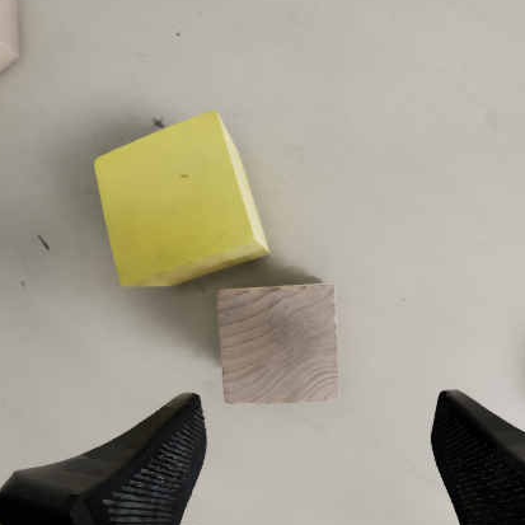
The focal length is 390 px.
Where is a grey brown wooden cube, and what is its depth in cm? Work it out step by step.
Position in the image: (271, 326)
Edges: (276, 286), (280, 403)
Apparent size = √((280 − 276)² + (403 − 286)²) = 117 px
True size ≈ 5.0 cm
Distance from the camera = focal length × true size ÷ apparent size = 390 × 5.0 ÷ 117 = 16.7 cm
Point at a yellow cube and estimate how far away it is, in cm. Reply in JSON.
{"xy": [197, 190], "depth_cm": 14.8}
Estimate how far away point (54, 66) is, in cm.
21.3
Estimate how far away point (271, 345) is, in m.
0.157
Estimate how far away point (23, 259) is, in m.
0.214
